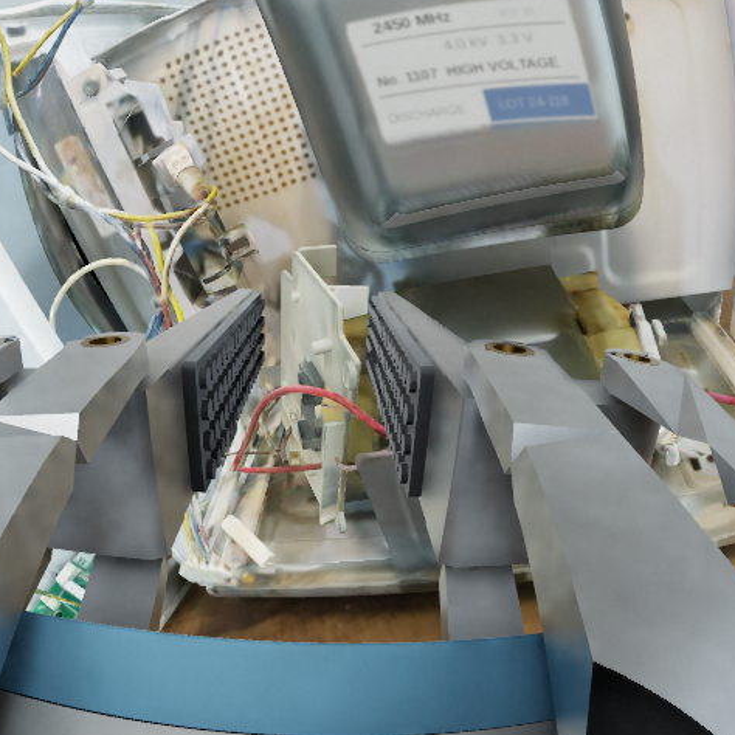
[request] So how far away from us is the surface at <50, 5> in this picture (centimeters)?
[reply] 14.5 centimeters
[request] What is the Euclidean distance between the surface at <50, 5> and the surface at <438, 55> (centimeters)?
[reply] 18.6 centimeters
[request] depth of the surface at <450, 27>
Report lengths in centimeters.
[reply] 8.1 centimeters
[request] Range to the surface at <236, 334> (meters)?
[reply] 0.089 meters
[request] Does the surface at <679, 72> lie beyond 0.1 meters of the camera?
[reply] yes
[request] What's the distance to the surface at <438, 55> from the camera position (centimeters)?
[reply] 8.4 centimeters
